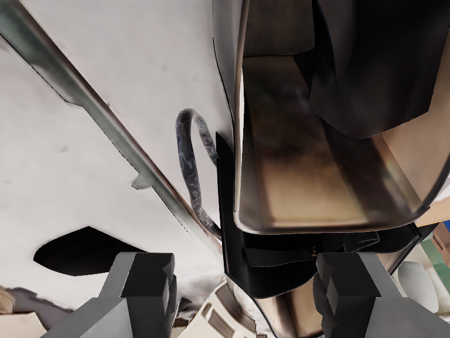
To point right at the point at (439, 78), the image-frame shift for the gripper is up.
The distance from the camera to the point at (325, 238) is thirty-four centimetres.
Right now, the point at (413, 143) is seventeen centimetres from the gripper tips.
Projected onto the approach axis, the distance from the fingertips to the point at (439, 78) comes to twelve centimetres.
Seen from the wrist camera, the point at (325, 238) is offset from the fingertips by ten centimetres right.
